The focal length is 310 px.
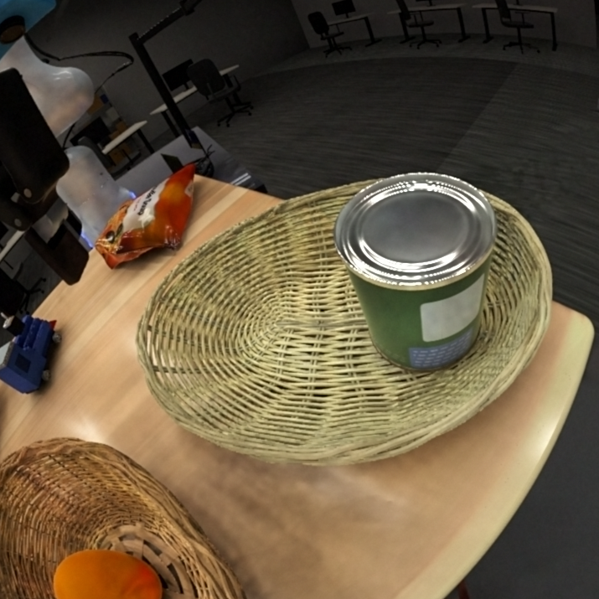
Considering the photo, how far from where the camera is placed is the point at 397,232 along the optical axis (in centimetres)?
11.6

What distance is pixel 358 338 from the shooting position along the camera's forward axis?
0.614 ft

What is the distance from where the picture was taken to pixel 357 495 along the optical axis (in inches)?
5.23

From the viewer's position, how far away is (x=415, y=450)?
13.6cm

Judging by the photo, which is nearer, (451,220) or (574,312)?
(451,220)

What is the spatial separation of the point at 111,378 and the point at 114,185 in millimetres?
459

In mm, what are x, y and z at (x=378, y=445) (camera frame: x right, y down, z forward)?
(27, 51, 97)

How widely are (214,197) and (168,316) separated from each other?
0.225 metres

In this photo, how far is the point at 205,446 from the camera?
176 millimetres

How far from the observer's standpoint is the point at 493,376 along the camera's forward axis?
10.3cm

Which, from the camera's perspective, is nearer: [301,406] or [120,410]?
[301,406]

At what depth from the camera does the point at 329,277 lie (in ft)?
0.702

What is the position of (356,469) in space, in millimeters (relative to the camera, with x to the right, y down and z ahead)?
(28, 88, 141)

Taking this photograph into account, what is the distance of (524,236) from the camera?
12.1cm

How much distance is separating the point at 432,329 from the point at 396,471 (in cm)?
7.6

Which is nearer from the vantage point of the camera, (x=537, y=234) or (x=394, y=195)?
(x=394, y=195)

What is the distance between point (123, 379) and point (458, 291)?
0.852 feet
